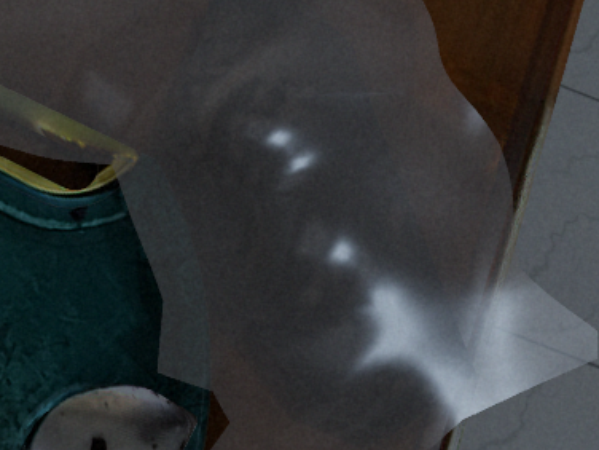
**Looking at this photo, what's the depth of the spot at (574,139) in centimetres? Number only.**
121.2

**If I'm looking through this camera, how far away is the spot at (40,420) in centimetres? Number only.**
26.7

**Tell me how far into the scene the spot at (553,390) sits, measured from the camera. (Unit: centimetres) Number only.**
108.2

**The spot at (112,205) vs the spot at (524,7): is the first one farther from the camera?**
no

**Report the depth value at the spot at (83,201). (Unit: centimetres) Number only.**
29.9

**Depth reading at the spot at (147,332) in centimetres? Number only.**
28.5

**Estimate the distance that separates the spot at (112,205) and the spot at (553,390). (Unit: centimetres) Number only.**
92.1

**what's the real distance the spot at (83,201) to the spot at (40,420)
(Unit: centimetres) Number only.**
7.8

